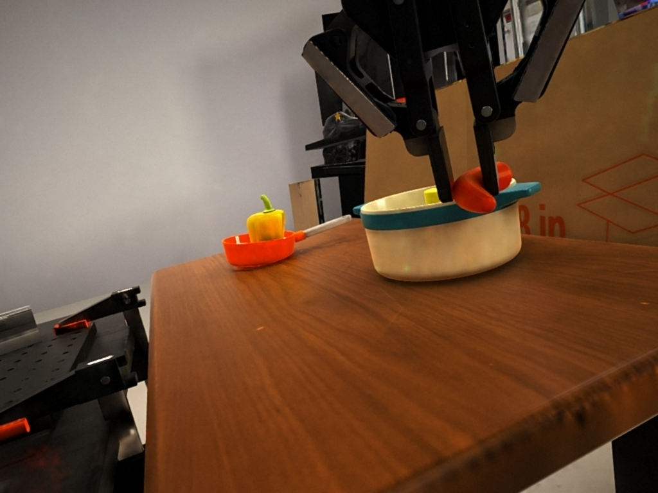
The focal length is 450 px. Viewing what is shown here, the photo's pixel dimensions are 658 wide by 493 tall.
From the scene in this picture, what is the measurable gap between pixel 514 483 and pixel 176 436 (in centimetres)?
13.4

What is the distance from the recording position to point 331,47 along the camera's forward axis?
0.705ft

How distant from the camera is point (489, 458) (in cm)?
14.7

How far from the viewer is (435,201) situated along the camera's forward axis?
0.355 m

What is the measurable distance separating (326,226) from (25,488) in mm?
375

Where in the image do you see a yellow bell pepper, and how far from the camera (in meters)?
(259, 228), 0.506 meters

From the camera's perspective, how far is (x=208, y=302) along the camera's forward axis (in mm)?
402

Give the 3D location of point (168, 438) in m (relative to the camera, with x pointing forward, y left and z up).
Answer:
(0.192, 0.069, -0.082)

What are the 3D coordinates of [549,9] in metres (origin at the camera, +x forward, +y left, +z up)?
(0.183, -0.090, 0.097)

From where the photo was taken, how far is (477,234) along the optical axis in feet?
1.007

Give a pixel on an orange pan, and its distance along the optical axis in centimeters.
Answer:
[247,250], 50.0 centimeters

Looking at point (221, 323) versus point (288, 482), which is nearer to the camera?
point (288, 482)

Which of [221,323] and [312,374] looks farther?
[221,323]

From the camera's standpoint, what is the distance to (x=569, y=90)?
383mm

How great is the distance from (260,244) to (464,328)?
303mm

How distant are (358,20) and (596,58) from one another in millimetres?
252

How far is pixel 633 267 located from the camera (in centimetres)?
27.0

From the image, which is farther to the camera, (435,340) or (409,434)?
(435,340)

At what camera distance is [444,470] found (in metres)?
0.143
